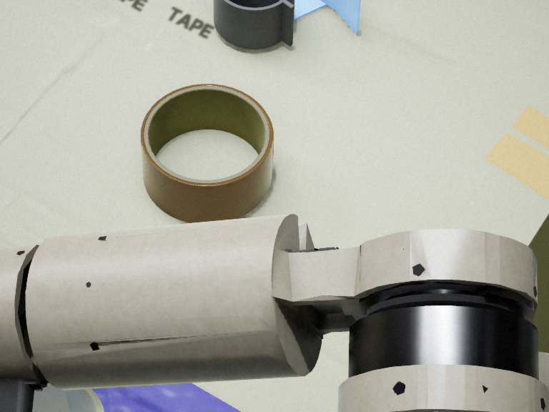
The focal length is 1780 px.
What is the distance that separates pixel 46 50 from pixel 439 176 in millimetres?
335

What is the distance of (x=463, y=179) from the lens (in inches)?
53.76

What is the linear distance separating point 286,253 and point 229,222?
0.033 meters

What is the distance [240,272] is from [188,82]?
70.0 cm

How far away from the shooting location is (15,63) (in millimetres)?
1427

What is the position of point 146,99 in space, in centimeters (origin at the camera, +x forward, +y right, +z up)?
(140.7, -10.2, 8.4)

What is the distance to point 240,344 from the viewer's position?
0.736 meters

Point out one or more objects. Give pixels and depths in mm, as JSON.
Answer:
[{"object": "brown tape roll", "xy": [161, 185], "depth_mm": 1315}]

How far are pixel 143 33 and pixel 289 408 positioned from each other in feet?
1.212

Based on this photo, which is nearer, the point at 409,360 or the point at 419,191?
the point at 409,360

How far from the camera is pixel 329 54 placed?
4.724 feet

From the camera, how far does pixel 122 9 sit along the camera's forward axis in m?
1.465

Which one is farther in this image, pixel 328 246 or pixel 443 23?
pixel 443 23

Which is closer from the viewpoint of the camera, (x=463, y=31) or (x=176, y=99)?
(x=176, y=99)

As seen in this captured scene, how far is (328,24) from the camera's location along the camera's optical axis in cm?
146.0

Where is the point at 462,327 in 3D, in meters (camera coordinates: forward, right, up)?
(0.691, 0.073, -0.047)

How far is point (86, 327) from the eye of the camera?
75.4cm

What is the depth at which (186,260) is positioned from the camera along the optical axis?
0.744 meters
